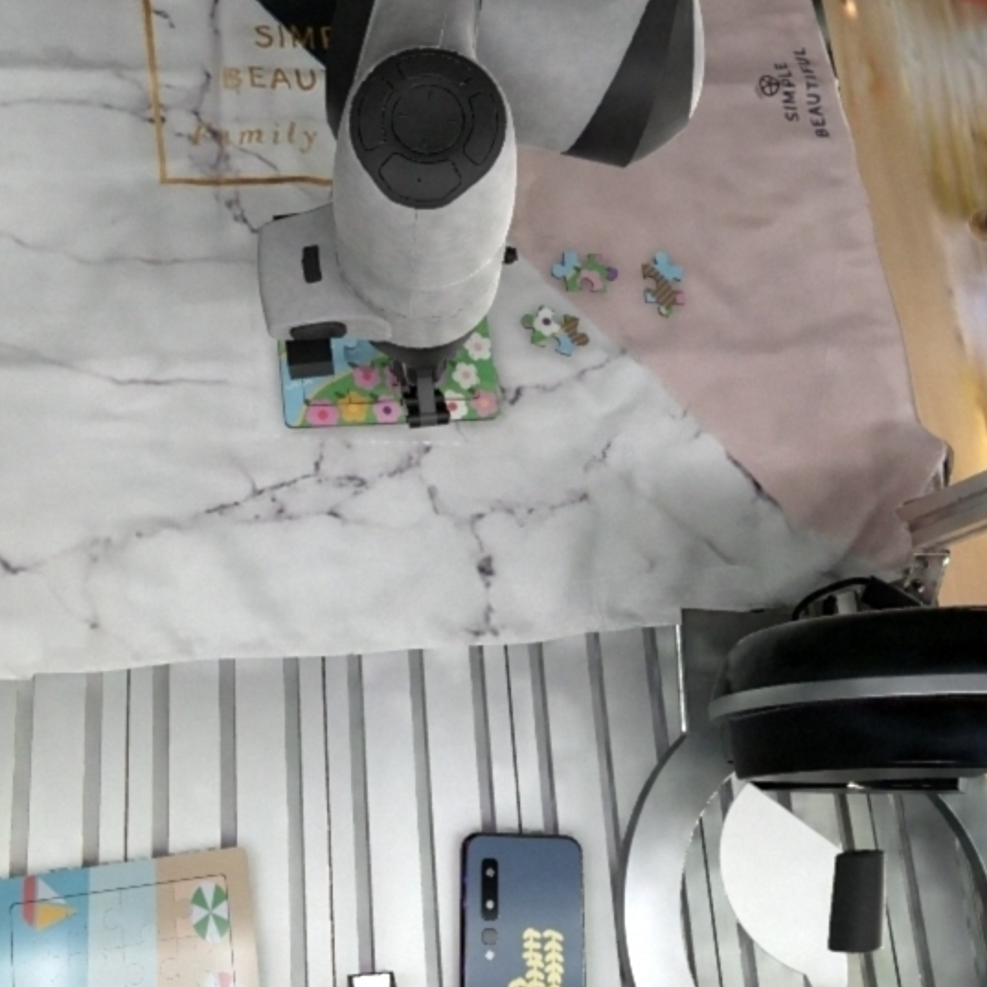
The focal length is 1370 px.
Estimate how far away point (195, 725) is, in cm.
82.6
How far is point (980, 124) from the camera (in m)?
2.105
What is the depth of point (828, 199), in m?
1.060
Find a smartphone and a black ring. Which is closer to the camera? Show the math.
Smartphone: at (508, 879), depth ≈ 82.0 cm
Black ring: at (941, 692), depth ≈ 67.0 cm
Compare the depths: 67.0 < 82.0
Closer: black ring
